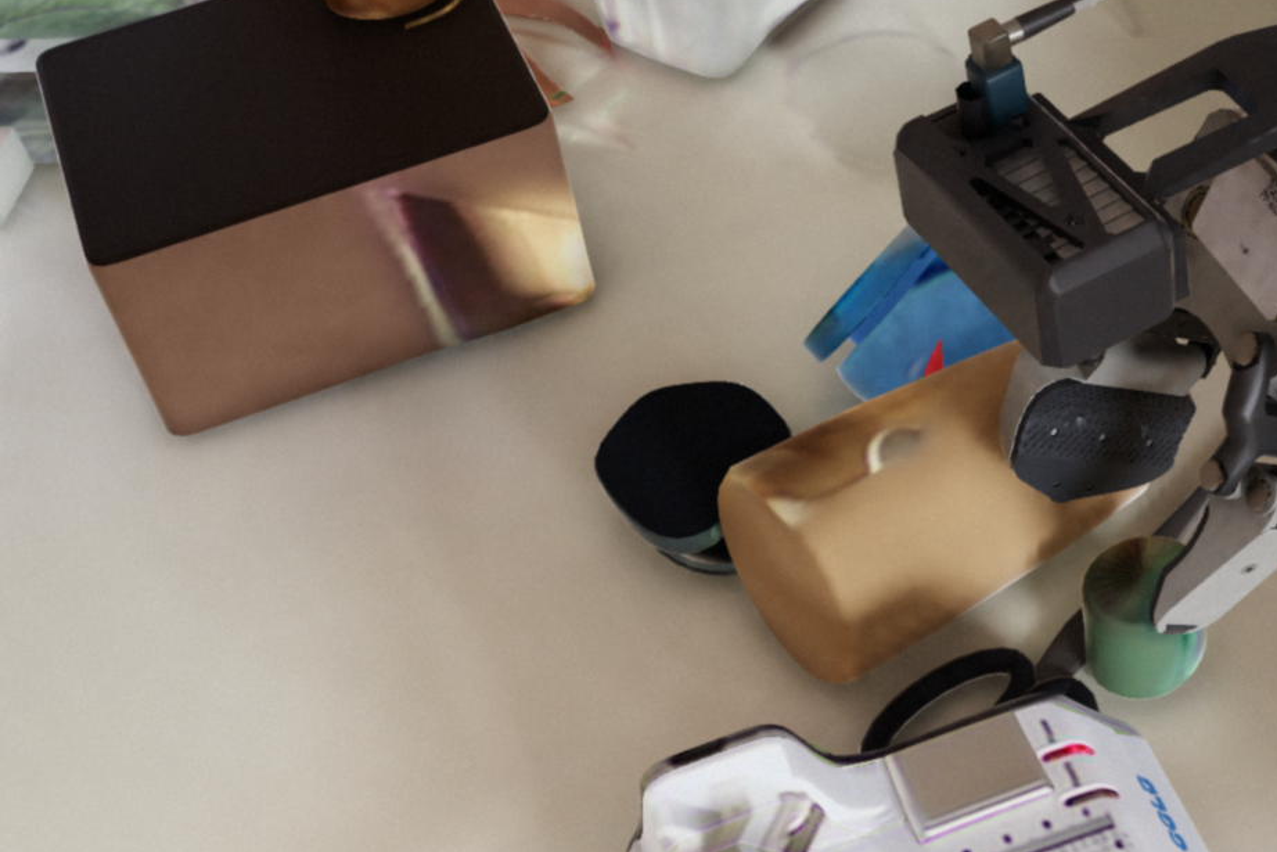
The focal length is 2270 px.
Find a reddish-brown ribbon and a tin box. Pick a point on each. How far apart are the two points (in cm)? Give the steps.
Reddish-brown ribbon: pixel (567, 17), depth ≈ 86.6 cm
Tin box: pixel (436, 191), depth ≈ 72.8 cm
Offset in the image plane ≈ 9.7 cm
Depth offset = 86.6 − 72.8 = 13.8 cm
Distance = √(offset in the image plane² + depth offset²) = √(9.7² + 13.8²) = 16.9 cm
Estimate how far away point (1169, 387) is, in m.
0.616
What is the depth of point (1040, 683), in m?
0.644
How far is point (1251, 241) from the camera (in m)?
0.554
